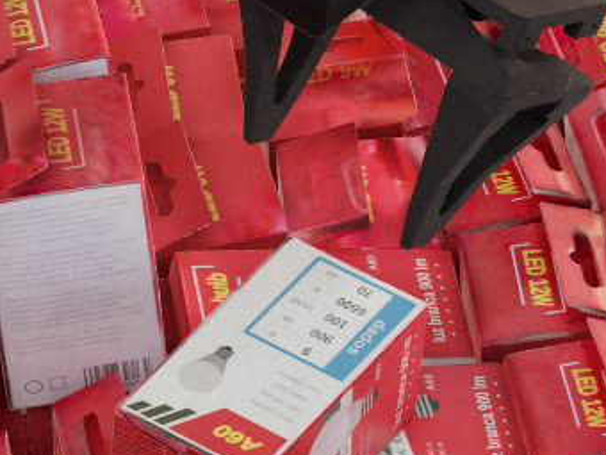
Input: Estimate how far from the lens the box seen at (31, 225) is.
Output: 1.81 m from the camera.
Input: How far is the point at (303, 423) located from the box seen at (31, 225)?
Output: Just about 0.12 m.
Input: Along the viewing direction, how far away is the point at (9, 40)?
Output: Its depth is about 1.85 m.
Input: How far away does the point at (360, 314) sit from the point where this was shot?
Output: Close to 1.82 m.
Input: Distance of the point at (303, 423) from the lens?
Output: Roughly 1.78 m.
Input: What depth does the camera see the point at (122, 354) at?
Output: It's roughly 1.87 m from the lens.
